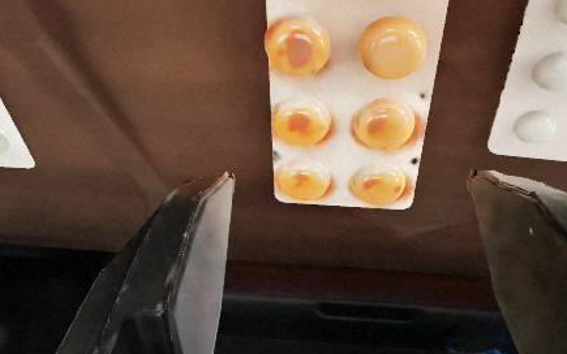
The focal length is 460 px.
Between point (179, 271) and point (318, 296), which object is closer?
point (179, 271)

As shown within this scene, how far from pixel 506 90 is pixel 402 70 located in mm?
31

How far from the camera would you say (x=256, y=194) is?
0.164m

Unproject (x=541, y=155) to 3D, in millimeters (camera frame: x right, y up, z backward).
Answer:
(77, 7, -134)

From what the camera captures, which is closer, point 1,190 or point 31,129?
point 31,129

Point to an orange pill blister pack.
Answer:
(322, 7)

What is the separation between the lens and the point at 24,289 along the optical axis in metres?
0.188

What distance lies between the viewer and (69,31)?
4.99 inches

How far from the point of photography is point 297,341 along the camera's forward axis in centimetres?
20.4

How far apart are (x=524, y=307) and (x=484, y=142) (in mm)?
66

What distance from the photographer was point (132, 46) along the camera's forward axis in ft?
0.418

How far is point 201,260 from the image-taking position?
0.076 metres

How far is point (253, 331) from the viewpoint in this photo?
20.2cm

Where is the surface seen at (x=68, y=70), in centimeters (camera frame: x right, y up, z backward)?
(-6.4, 3.2, -13.6)

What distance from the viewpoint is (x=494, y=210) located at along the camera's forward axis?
9.3 centimetres

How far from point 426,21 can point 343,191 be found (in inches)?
2.54

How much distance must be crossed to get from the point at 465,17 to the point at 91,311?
0.334 ft

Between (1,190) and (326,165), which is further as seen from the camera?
(1,190)
